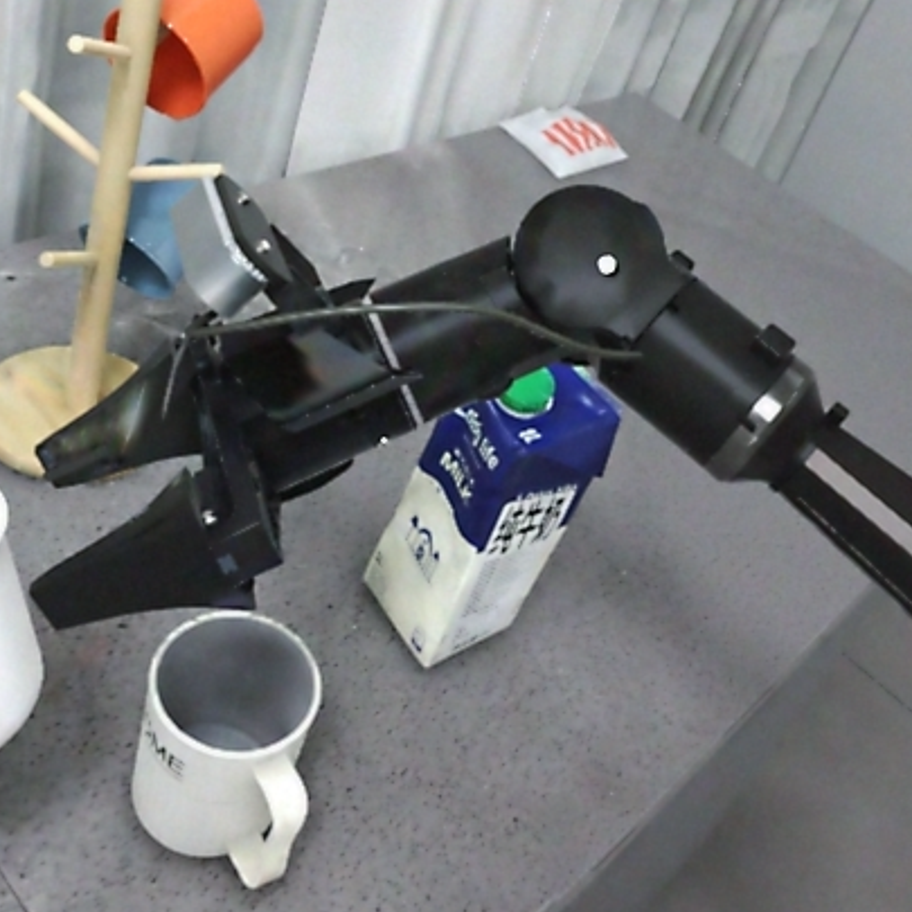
Operator: For the cream white mug located at (217, 723), is its width over 0.033 m?
Robot: Yes.
Operator: The length of the cream white mug located at (217, 723) is what, in meters? Leave out the unit.
Robot: 0.120
Operator: Please estimate how far the flat white packet located at (564, 140) lies from the blue white milk carton located at (474, 566). Give it in meters. Leave out the unit.
Robot: 0.749
